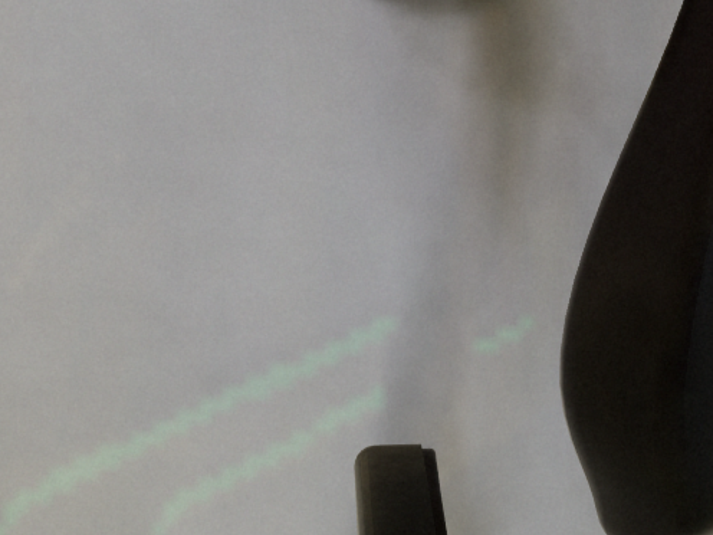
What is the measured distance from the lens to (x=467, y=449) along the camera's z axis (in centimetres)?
26.7

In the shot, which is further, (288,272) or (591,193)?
(591,193)

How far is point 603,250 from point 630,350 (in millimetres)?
12

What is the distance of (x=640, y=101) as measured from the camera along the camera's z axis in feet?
0.912

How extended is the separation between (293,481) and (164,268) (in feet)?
0.134

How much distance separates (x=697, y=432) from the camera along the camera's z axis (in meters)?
0.202

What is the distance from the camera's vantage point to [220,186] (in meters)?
0.221

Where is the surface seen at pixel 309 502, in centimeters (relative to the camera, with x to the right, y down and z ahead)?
(-0.6, 3.3, 24.5)

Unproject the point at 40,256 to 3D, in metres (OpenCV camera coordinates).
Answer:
(-0.036, -0.001, 0.204)

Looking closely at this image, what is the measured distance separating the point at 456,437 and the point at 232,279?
0.180ft

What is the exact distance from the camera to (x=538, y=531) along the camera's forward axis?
284mm

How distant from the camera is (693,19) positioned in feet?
0.667

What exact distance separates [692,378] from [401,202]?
5.9cm

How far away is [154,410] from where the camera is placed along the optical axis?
0.221m

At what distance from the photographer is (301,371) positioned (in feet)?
0.781

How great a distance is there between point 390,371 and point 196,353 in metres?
0.037

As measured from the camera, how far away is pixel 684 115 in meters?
0.202

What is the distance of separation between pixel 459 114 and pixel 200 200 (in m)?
0.047

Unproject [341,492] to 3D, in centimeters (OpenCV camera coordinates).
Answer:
(-0.2, 3.2, 24.9)
